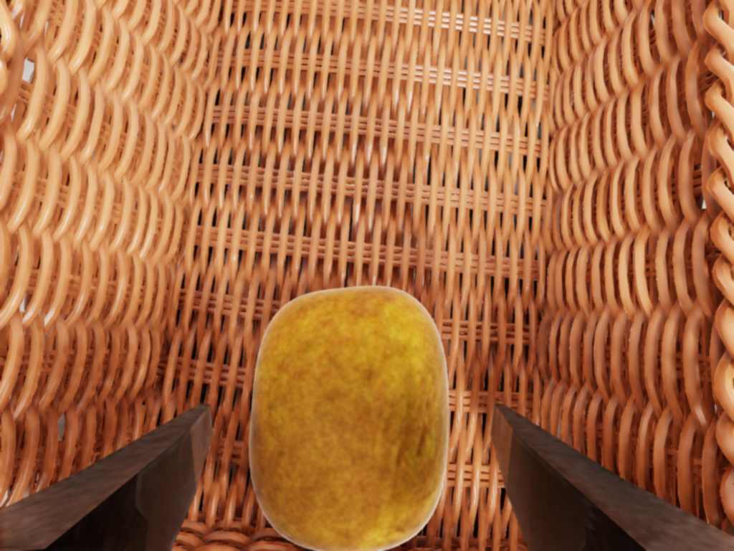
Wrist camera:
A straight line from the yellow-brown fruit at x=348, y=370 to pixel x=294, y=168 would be 8.2 cm long.
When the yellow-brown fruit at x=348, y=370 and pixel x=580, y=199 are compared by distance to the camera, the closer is the yellow-brown fruit at x=348, y=370.
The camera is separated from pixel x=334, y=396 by 10.4 cm.
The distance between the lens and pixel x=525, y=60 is 16.6 cm.
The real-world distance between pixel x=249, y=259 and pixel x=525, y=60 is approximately 12.6 cm.
